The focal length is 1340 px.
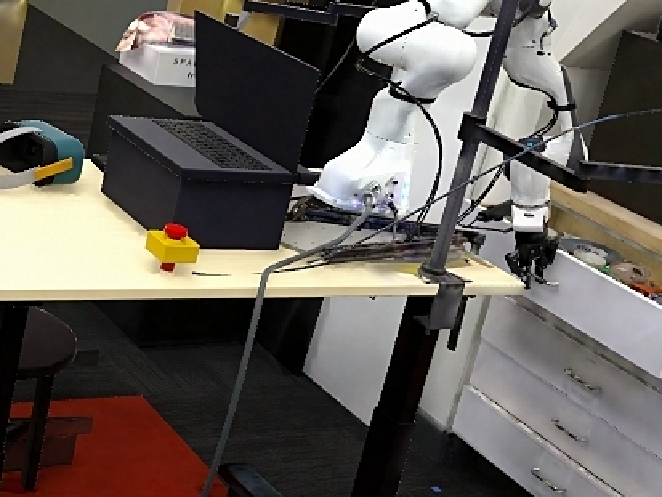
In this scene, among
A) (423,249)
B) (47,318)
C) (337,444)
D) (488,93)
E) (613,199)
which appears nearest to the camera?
(488,93)

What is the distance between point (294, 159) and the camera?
2466 millimetres

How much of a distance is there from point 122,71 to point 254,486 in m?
1.567

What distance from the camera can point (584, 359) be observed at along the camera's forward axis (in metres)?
3.450

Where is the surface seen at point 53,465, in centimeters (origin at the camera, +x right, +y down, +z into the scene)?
(-69.5, 54.9, 332.5)

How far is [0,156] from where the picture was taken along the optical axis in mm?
2614

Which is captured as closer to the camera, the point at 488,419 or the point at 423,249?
the point at 423,249

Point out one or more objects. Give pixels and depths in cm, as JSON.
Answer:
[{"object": "laptop computer", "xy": [268, 93], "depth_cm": 253.6}, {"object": "white drawer", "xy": [637, 411], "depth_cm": 332.0}, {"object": "black box", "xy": [207, 222], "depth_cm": 241.4}, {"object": "headset", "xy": [37, 149], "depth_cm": 260.7}]

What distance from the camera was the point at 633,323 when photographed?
2997 millimetres

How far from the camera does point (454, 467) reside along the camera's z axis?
153.18 inches

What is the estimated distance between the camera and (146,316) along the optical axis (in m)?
4.101

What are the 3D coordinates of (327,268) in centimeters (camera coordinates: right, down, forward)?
(-0.7, 3.7, 250.6)

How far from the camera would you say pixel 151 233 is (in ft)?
7.447

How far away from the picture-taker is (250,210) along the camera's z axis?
245.9 centimetres

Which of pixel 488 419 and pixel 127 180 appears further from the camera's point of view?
pixel 488 419

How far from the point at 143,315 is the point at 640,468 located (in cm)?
155.2

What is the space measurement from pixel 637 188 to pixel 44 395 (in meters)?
1.536

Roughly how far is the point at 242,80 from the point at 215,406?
150.6 cm
